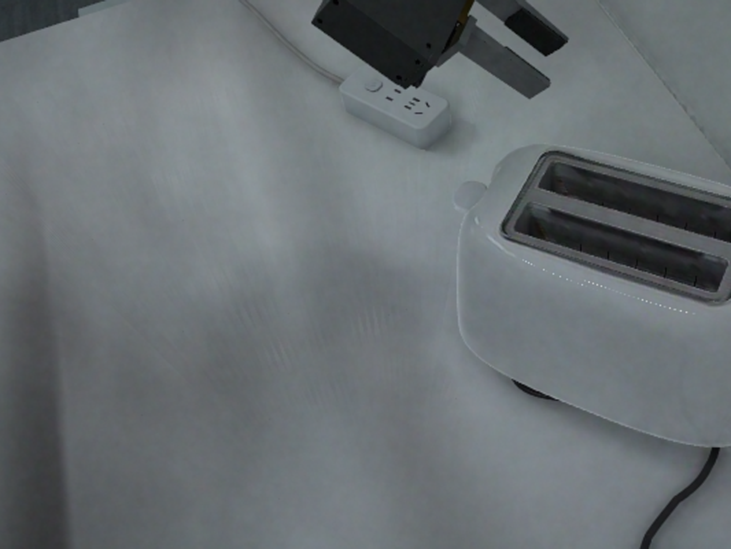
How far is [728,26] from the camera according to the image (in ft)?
2.501

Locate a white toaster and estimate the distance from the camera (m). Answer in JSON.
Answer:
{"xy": [564, 268], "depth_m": 0.591}

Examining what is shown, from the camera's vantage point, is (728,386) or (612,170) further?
(612,170)

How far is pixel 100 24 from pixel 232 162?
1.080ft

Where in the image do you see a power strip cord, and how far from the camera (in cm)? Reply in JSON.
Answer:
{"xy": [259, 17], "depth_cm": 104.5}

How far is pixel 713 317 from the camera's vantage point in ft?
1.819

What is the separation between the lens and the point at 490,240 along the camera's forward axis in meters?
0.616

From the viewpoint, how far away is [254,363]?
2.564 ft

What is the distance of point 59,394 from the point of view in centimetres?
79.4

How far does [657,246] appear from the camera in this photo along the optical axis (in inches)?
23.63

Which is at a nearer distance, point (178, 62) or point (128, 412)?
point (128, 412)

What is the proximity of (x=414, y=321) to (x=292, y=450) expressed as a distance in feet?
0.503

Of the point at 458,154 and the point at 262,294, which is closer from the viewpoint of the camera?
the point at 262,294

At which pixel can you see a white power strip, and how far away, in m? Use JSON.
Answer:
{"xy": [370, 99], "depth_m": 0.912}

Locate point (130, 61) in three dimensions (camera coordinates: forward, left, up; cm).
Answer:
(106.2, 27.7, 25.2)

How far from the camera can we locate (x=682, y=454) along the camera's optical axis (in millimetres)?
673

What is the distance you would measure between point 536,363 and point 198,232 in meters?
0.378

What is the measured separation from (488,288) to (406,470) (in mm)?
163

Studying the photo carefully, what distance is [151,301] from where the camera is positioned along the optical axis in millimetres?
840

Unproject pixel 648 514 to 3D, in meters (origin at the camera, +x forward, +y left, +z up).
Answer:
(0.651, -0.203, -0.172)

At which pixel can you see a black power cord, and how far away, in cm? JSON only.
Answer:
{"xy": [708, 464], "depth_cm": 65.4}
